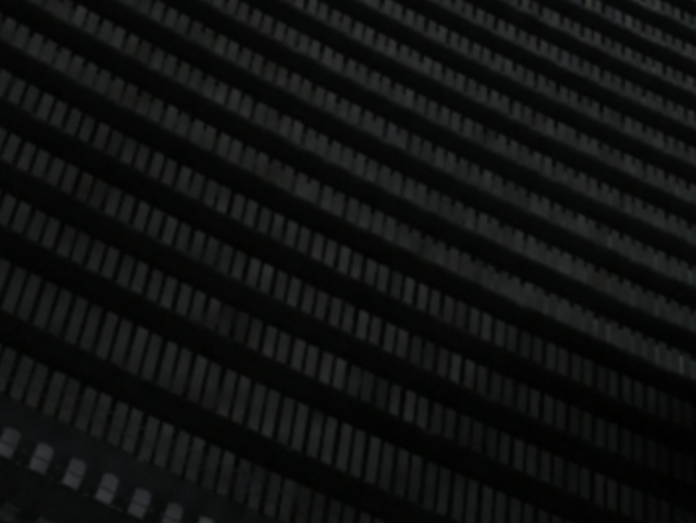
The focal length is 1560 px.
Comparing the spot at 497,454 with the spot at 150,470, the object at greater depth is the spot at 497,454.
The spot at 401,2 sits 0.20 metres from the camera.
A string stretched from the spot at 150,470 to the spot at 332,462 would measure 0.02 metres.
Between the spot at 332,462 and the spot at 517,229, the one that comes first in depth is the spot at 332,462.
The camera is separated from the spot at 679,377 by 0.18 metres.
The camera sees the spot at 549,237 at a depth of 0.18 metres.
